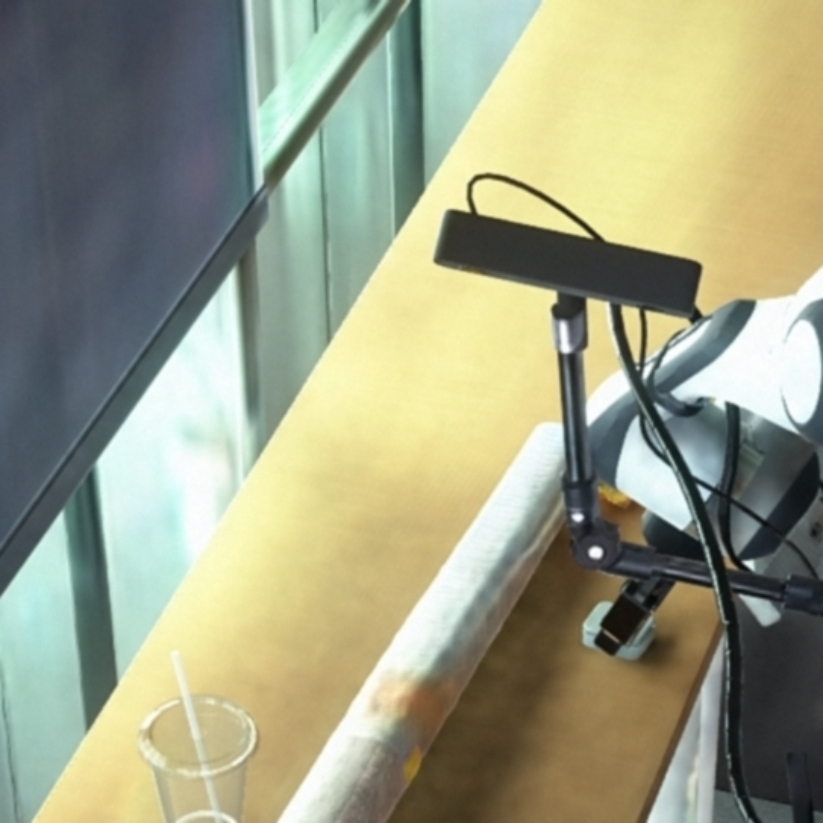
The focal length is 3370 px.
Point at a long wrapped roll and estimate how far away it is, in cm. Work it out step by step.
Position in the image: (355, 763)
Opposite edges: (392, 641), (466, 686)
Apparent size = sqrt((466 - 392)**2 + (686 - 641)**2) = 87 px
Actual size ~ 7.2 cm
Depth = focal length * actual size / apparent size = 3370 * 7.2 / 87 = 278.9 cm
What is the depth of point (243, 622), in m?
2.906
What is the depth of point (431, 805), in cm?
271.0
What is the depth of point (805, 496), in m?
2.584
